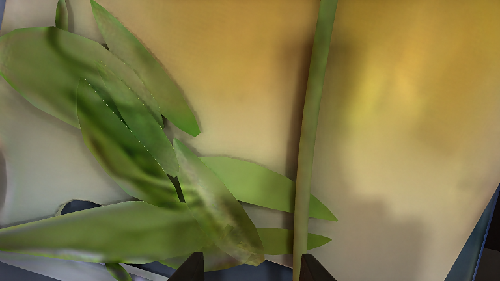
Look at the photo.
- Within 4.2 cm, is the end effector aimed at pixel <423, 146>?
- No
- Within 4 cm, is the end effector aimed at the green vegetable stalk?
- No
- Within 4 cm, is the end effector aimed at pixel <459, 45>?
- No
